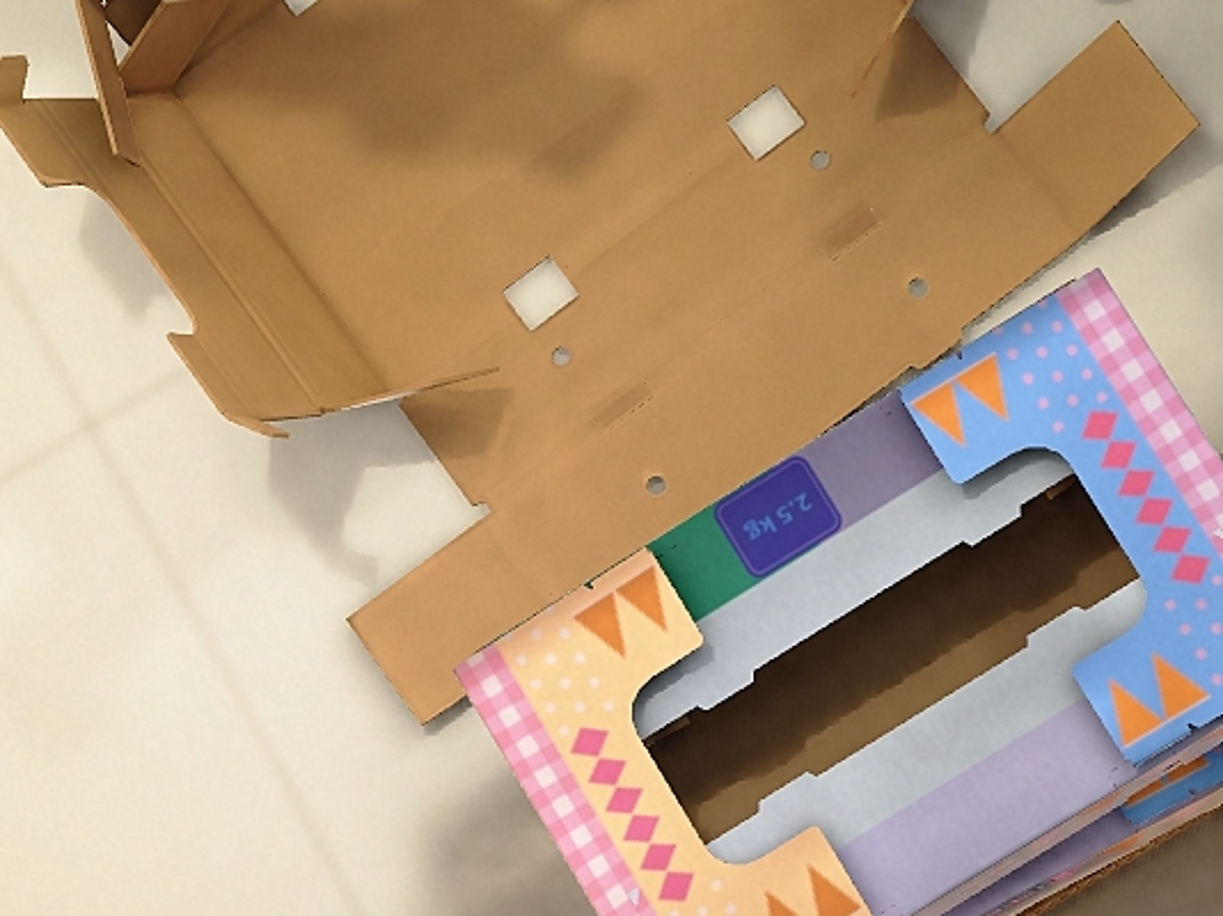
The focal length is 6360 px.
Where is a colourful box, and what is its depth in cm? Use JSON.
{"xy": [1018, 628], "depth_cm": 356.2}
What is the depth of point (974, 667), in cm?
356.4
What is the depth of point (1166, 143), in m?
3.77
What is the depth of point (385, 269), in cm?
390.3
